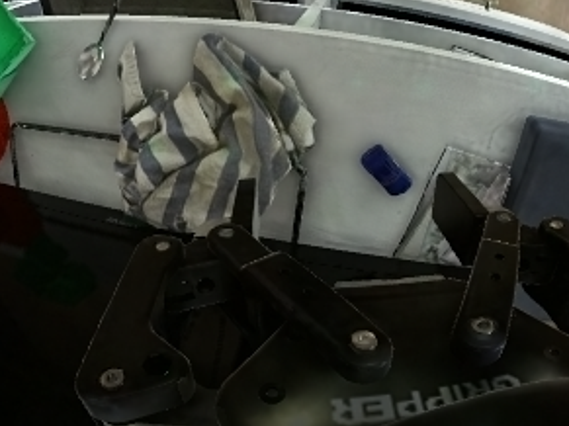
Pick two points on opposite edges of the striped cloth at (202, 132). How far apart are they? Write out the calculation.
Actual span ≈ 22.1 cm
Edge pixels: (121, 129), (312, 137)
Apparent span = √((312 - 121)² + (137 - 129)²) = 191 px
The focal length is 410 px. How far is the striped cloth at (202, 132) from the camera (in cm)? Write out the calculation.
Depth = focal length × actual span / apparent span = 410 × 22.1 / 191 = 47.4 cm
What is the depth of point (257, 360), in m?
0.077
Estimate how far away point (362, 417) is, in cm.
6.3
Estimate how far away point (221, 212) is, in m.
0.461
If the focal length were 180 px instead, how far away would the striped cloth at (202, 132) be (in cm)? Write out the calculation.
Depth = focal length × actual span / apparent span = 180 × 22.1 / 191 = 20.8 cm
